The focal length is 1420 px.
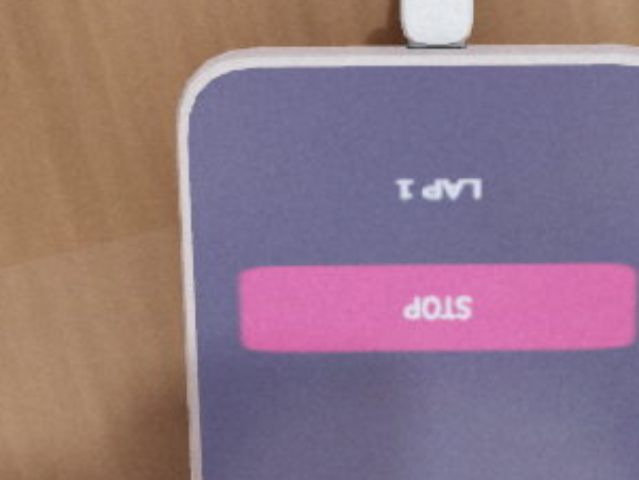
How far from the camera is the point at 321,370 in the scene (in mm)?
213

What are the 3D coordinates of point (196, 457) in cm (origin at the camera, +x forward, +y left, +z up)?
(21.8, 1.9, -3.3)

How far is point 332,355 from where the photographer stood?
0.213 metres

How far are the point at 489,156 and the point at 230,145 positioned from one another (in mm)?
37

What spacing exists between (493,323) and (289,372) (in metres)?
0.031

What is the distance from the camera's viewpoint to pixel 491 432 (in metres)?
0.214

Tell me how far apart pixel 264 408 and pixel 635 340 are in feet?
0.186

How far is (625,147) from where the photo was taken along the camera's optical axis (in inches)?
7.99

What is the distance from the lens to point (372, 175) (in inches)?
8.09

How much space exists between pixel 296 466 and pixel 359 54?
6.3 centimetres

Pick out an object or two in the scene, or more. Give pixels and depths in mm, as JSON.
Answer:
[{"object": "white cable plug", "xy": [448, 5], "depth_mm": 201}, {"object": "smartphone", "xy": [438, 287], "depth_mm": 209}]

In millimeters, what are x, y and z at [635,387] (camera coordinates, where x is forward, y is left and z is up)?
(212, -48, -22)

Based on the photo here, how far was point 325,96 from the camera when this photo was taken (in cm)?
20.3

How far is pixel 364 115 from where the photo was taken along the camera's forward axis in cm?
20.3

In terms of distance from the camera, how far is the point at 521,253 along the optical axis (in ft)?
0.681
